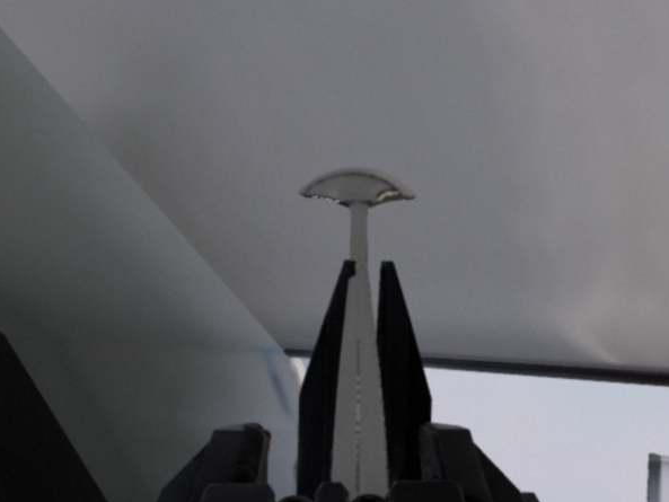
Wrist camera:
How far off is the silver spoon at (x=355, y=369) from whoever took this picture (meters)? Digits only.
0.21
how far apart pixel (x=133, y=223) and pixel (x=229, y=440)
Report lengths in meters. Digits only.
1.92
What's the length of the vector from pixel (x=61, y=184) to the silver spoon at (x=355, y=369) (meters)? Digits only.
1.83
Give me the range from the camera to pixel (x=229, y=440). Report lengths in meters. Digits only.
0.16
